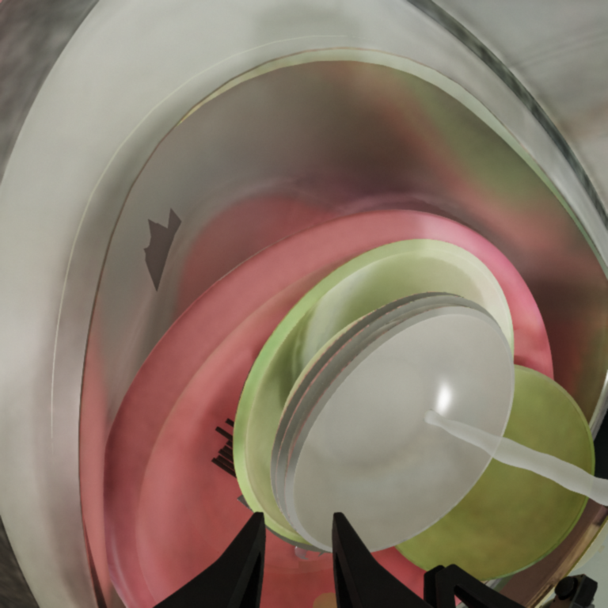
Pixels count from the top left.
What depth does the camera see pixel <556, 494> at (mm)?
The depth of pixel <556, 494> is 180 millimeters.
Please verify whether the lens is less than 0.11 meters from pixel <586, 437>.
no
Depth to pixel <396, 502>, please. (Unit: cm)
The camera is separated from pixel <396, 502> by 17.9 centimeters.
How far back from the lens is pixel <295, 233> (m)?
Measured from the camera, pixel <295, 233> is 0.123 meters away.
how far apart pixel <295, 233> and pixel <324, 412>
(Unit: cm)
The 3D distance between pixel <295, 233> and pixel <324, 412> comes to 10.3 centimeters.
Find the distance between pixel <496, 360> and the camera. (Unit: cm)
The distance from the camera to pixel <496, 360> is 16.4 centimeters.
